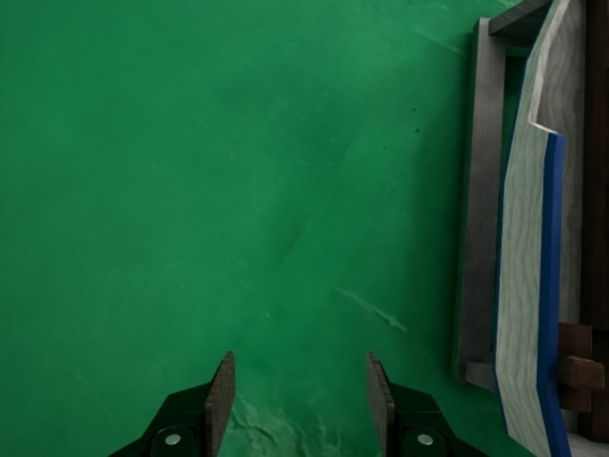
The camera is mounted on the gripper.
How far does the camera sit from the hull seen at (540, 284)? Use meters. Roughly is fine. 0.17 metres
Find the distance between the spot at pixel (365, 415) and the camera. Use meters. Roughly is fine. 0.26 metres
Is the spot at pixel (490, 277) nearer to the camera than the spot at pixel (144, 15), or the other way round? The spot at pixel (490, 277)
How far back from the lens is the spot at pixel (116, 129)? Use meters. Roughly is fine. 0.30 metres
